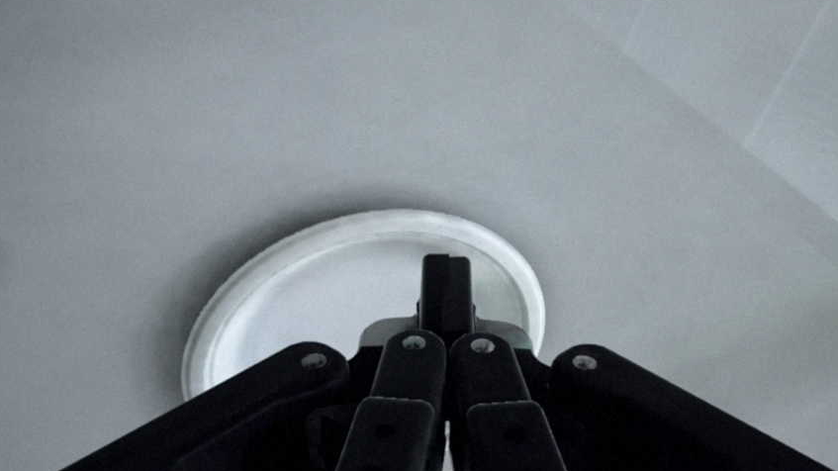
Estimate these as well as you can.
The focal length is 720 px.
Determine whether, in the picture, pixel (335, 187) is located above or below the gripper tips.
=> above
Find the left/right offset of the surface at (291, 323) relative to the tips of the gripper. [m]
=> left by 0.062 m
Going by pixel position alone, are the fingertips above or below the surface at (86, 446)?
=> above
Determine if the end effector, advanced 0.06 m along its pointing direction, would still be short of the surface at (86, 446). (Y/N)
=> Y
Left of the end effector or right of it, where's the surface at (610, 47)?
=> right
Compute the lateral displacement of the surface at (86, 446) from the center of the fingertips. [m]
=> left by 0.150 m
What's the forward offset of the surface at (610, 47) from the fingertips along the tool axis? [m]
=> approx. 0.110 m
